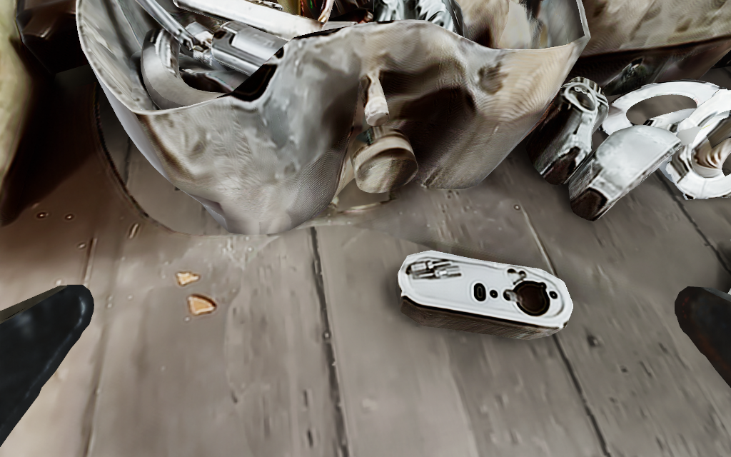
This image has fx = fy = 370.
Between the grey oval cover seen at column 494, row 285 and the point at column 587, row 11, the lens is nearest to the grey oval cover seen at column 494, row 285.
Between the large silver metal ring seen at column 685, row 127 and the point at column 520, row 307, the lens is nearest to the point at column 520, row 307.
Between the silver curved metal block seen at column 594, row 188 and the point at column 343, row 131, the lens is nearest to the point at column 343, row 131.
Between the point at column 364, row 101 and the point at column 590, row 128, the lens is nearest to the point at column 364, row 101.
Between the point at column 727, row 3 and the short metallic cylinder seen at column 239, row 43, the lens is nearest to the short metallic cylinder seen at column 239, row 43.
